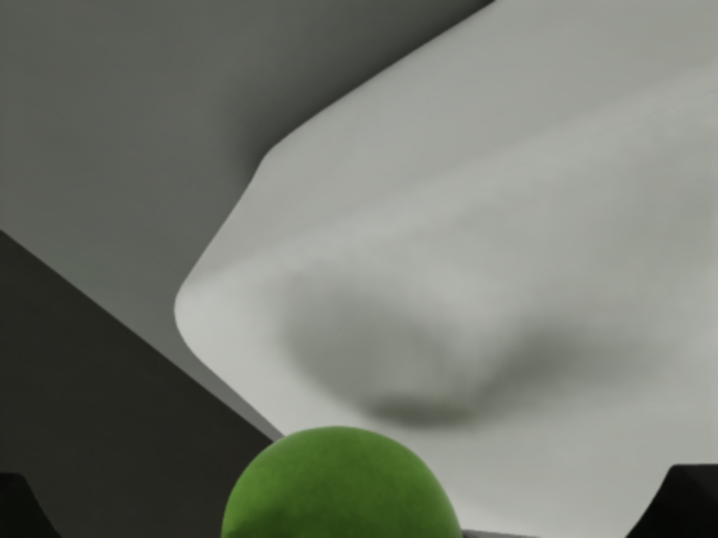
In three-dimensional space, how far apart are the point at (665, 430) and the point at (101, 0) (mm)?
277 mm.
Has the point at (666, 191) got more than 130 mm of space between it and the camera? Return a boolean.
False
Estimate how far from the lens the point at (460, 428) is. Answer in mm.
159 mm.
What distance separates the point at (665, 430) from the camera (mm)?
126 mm.
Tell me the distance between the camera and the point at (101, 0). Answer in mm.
198 mm.
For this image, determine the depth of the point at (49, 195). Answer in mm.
306 mm.
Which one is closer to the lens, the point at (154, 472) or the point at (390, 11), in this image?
The point at (390, 11).
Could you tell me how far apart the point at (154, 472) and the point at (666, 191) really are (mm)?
631 mm.
